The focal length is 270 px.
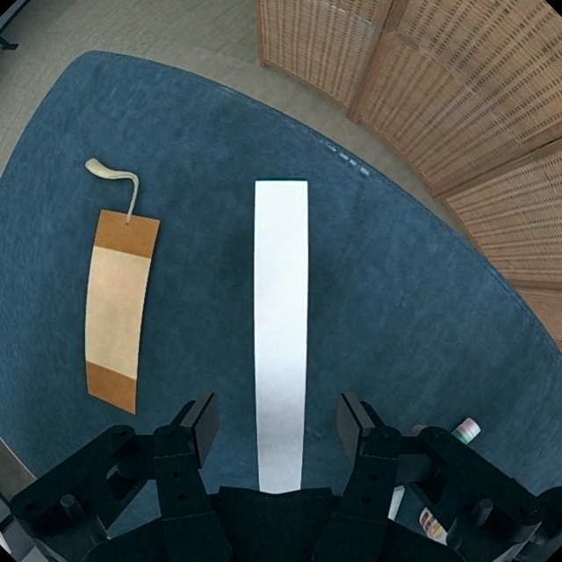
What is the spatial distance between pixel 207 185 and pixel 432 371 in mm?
278

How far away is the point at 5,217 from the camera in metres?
0.23

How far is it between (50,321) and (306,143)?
0.35m

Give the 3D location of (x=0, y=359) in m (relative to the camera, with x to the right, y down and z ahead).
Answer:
(-0.444, 0.124, 0.237)

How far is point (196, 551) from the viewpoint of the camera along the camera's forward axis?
28 millimetres

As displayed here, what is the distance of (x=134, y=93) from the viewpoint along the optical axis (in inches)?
8.60

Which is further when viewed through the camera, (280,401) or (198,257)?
(198,257)

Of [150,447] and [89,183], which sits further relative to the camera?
[89,183]

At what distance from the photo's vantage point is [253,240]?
0.22 m

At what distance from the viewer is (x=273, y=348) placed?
114 millimetres

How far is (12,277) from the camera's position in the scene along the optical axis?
231 mm

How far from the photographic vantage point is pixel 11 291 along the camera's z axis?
0.759ft

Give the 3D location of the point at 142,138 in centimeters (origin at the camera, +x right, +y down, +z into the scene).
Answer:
(-14.2, -14.7, 22.1)

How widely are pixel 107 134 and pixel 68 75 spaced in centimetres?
18.9

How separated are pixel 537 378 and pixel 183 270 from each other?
45.9cm

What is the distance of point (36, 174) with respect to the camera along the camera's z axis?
0.736ft

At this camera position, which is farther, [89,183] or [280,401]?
[89,183]

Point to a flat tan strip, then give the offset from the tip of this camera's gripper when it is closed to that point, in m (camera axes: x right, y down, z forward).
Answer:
[118,293], offset (-0.154, -0.054, 0.099)
